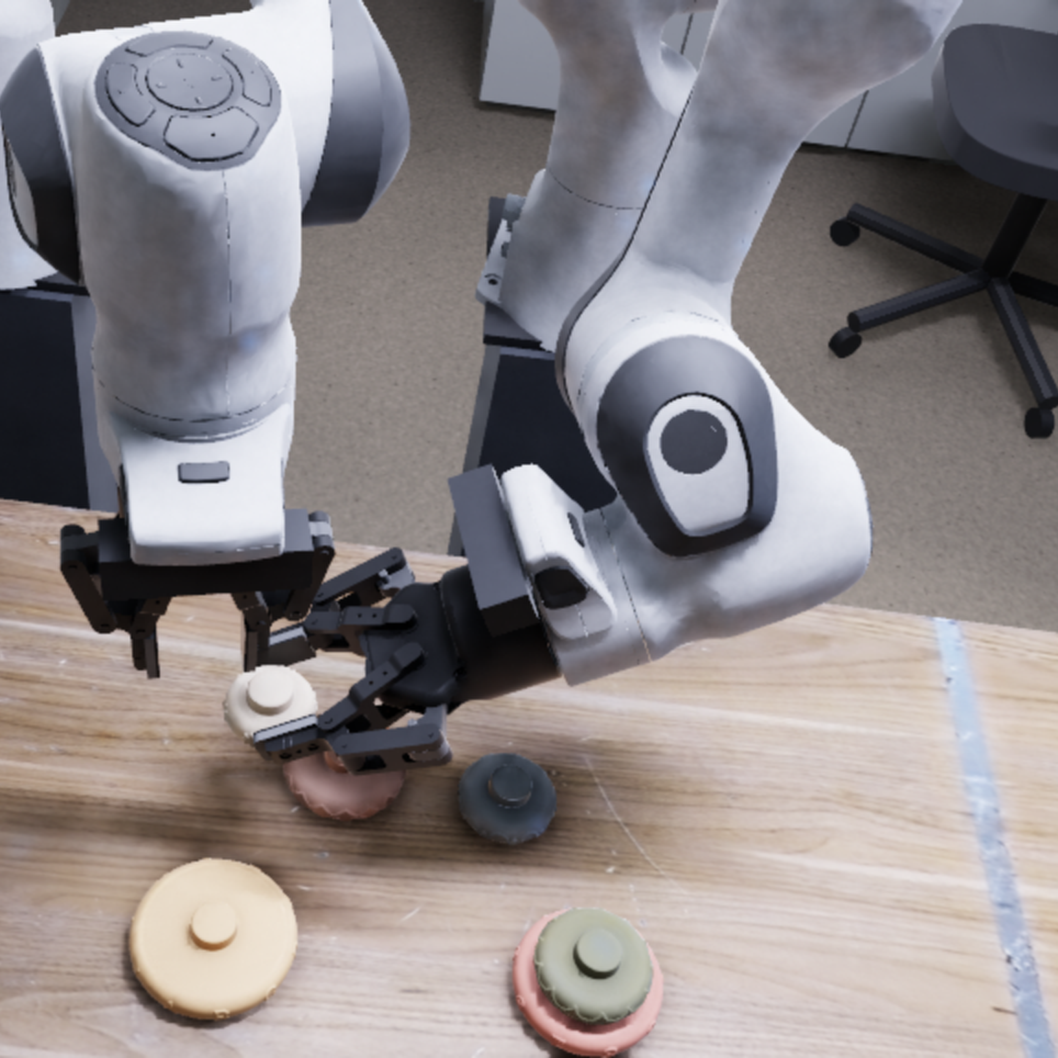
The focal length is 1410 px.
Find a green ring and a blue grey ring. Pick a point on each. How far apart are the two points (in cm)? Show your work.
Green ring: pixel (601, 978), depth ~ 77.1 cm
Blue grey ring: pixel (511, 792), depth ~ 85.8 cm
Gap in the image plane ~ 9.5 cm
Depth gap = 85.8 - 77.1 = 8.7 cm
Distance = sqrt(gap in the image plane**2 + depth gap**2) = sqrt(9.5**2 + 8.7**2) = 12.9 cm
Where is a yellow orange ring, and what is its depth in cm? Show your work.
Pixel: (215, 963)
Edges: (130, 930), (297, 948)
Apparent span = sqrt((297 - 130)**2 + (948 - 930)**2) = 168 px
Physical span ~ 9.3 cm
Depth = focal length * physical span / apparent span = 1410 * 9.3 / 168 = 78.1 cm
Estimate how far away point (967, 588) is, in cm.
225.3
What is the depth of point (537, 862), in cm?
85.8
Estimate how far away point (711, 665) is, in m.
0.98
